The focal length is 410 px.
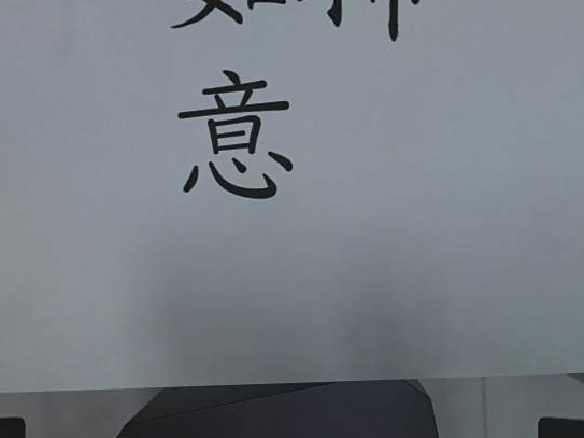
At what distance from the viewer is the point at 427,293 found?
9.41 inches

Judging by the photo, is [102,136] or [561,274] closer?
[561,274]

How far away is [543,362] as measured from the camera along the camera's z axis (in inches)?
9.13

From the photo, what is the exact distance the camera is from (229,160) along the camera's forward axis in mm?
252

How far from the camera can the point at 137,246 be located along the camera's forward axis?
0.25m

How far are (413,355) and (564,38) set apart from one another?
213 mm

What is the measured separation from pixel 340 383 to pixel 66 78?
63.2cm

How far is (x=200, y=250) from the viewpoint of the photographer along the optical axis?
0.822 ft

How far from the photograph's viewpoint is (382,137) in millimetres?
246

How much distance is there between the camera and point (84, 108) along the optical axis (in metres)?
0.26

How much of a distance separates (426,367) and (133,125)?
0.751 feet

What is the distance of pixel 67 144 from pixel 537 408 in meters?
1.10

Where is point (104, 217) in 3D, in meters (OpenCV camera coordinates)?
(-0.112, 0.000, 0.256)

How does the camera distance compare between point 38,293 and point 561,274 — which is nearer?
point 561,274

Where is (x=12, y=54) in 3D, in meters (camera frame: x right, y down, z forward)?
(-0.170, -0.100, 0.265)

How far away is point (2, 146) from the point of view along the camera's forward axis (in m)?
0.26

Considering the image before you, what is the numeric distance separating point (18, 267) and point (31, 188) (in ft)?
0.16

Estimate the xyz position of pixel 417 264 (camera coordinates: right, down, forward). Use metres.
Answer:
(0.076, 0.027, 0.240)

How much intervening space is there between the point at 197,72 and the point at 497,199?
0.648 feet

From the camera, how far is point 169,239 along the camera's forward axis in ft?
0.83
